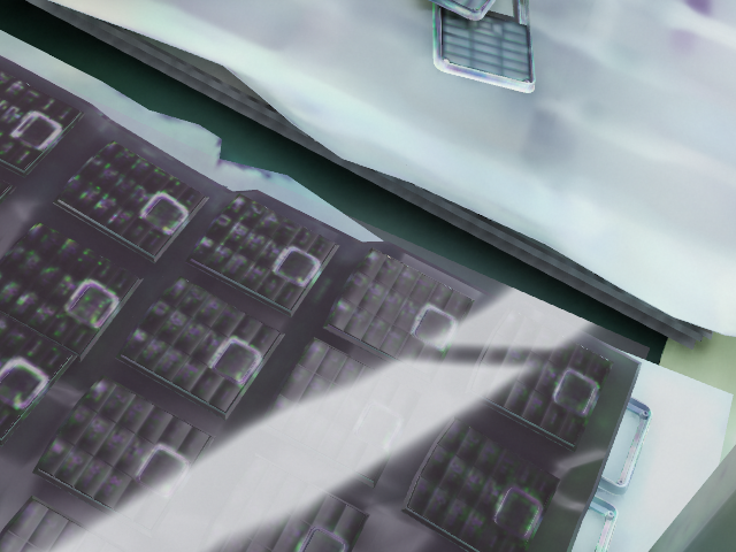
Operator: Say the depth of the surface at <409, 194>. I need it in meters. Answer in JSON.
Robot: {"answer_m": 0.768}
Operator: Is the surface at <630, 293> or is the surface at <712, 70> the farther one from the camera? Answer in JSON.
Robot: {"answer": "surface at <712, 70>"}
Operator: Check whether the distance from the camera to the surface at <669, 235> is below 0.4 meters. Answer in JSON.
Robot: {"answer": false}
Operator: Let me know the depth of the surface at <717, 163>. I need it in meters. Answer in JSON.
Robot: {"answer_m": 0.813}
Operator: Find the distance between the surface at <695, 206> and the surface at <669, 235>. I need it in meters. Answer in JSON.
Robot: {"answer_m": 0.031}
